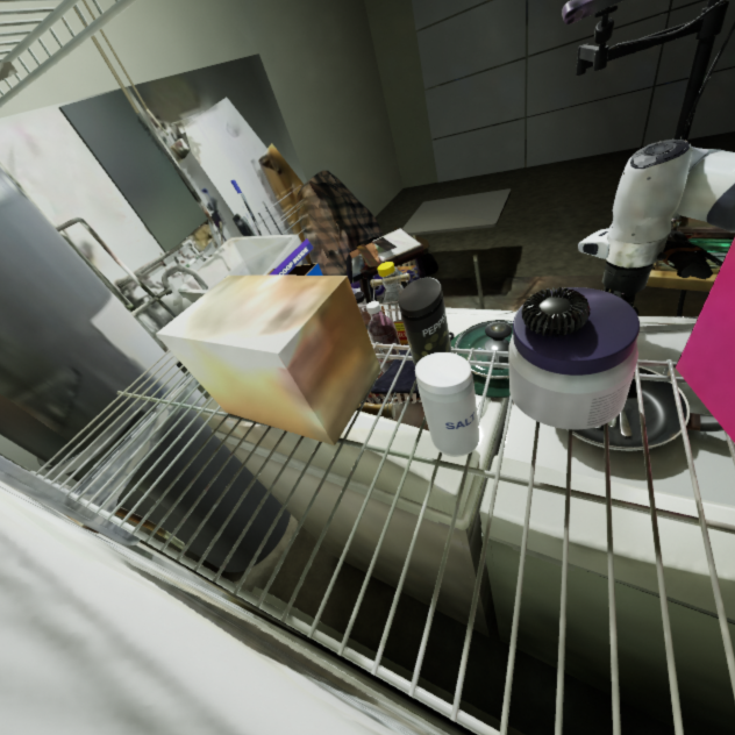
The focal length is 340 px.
The depth of pixel (15, 414) is 83.8 centimeters.
Between pixel (432, 206) and pixel (297, 707), the one that comes first in depth is pixel (297, 707).
By my estimate, the box located at (254, 334) is 29.6 centimeters from the camera.
The camera is separated from the dark scrubber located at (544, 315) by 25.8 centimeters.
